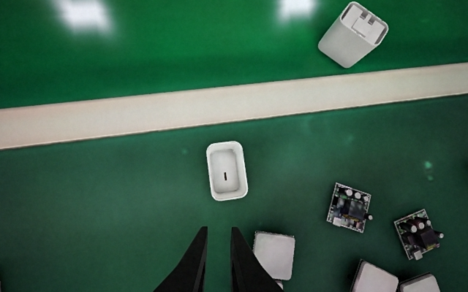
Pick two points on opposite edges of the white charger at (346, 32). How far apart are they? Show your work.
Actual size ≈ 4.5 cm
Edges: (333, 22), (371, 50)
Apparent size = √((371 - 333)² + (50 - 22)²) = 47 px
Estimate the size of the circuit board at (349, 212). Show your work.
Actual size ≈ 4.0 cm
Edges: (346, 227), (356, 189)
Apparent size = √((356 - 346)² + (227 - 189)²) = 39 px
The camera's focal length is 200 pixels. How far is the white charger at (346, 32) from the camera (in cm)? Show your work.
Distance = focal length × actual size / apparent size = 200 × 4.5 / 47 = 19.1 cm
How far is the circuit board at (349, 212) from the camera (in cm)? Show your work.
Distance = focal length × actual size / apparent size = 200 × 4.0 / 39 = 20.5 cm
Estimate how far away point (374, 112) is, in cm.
22.3
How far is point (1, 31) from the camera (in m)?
0.20
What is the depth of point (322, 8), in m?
0.23
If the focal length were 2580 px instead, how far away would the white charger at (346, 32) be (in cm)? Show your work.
Distance = focal length × actual size / apparent size = 2580 × 4.5 / 47 = 247.0 cm
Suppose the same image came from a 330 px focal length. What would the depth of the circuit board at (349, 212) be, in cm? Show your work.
Distance = focal length × actual size / apparent size = 330 × 4.0 / 39 = 33.8 cm
